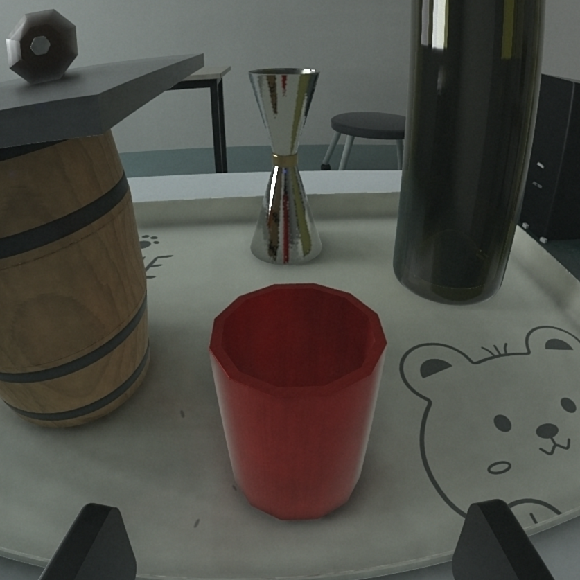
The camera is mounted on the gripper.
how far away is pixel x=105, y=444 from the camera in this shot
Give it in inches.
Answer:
About 5.8 inches from the camera.
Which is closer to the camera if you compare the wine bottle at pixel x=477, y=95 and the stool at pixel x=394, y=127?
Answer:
The wine bottle is closer.
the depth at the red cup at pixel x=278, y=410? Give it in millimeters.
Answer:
Roughly 90 millimeters.
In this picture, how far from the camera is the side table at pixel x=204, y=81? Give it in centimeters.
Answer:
Roughly 158.9 centimeters.
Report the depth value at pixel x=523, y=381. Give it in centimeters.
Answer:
The camera is 17.1 centimeters from pixel x=523, y=381.
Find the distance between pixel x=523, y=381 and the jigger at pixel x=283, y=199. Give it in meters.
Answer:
roughly 0.167 meters
